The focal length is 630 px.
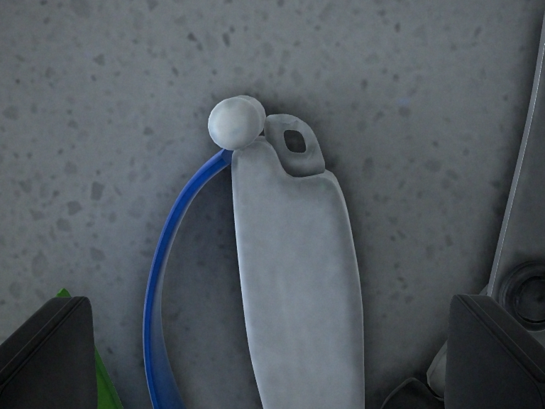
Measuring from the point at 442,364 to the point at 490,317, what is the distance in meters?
0.09

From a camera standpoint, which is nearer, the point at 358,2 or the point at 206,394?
the point at 358,2

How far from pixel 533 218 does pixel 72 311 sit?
0.403 ft

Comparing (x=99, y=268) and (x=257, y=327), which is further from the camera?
(x=99, y=268)

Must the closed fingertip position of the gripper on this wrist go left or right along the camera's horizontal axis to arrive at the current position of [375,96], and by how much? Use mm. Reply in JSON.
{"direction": "right", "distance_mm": 28}

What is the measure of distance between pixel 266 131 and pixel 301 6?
0.04 meters

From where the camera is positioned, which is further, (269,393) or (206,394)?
(206,394)

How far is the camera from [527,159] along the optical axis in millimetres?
164

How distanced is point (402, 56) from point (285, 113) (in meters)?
0.03

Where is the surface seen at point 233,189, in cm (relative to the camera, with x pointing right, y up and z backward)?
(-0.9, 0.4, -15.4)

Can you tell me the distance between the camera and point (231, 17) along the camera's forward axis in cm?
16.7

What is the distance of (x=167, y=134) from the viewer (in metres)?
0.17

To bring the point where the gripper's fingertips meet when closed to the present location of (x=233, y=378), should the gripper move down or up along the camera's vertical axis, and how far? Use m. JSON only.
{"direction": "down", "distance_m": 0.028}

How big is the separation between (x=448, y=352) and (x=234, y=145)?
0.07m

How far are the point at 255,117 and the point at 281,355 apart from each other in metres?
0.06

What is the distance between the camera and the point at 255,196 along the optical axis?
151 millimetres

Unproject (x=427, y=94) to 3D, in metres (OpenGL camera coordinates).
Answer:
(0.042, 0.030, -0.170)

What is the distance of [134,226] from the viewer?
0.18 m

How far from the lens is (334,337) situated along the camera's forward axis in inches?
6.22

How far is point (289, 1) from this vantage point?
167 mm

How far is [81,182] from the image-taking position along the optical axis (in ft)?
0.58

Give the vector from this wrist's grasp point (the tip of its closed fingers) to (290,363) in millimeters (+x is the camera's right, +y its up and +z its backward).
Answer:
(5, -16, -49)

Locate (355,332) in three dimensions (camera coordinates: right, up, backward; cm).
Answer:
(2.1, -3.2, -15.9)

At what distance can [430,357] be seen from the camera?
0.606ft

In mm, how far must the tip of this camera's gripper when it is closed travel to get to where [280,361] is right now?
51
